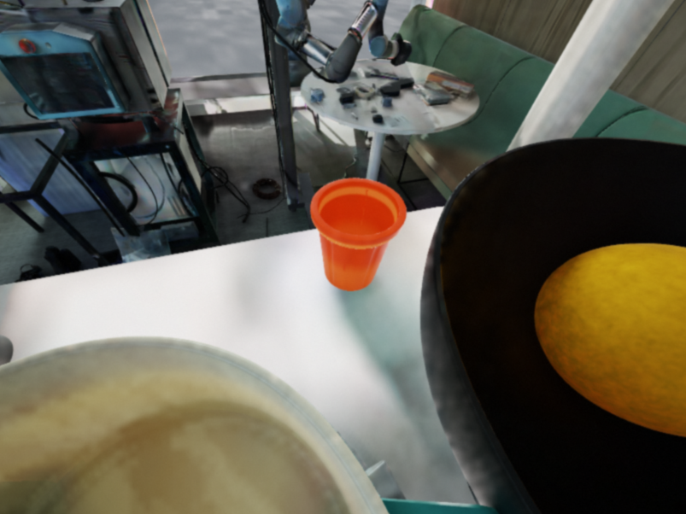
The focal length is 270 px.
The distance from the camera to the orange container at column 350, row 212 is 17.1 cm.
Relative to the camera, the spot at pixel column 660, row 311 sits at a depth of 8.2 cm.
By my estimate, the equipment cabinet at column 108, row 76 is 91.3 cm from the camera.
The distance from the camera to the yellow ball toy at column 661, row 370 is 8.0 cm.
Seen from the camera, the spot at pixel column 510, row 360 lies at a depth of 12.2 cm.
From the viewpoint of this photo, the spot at pixel column 201, row 238 is 154.4 cm away.
The equipment cabinet at column 108, row 76 and the yellow ball toy at column 661, row 370 sit about 138.0 cm from each other.
Between the spot at pixel column 542, row 112 and the spot at pixel column 611, row 148, the one that comes first in depth is the spot at pixel column 611, row 148.
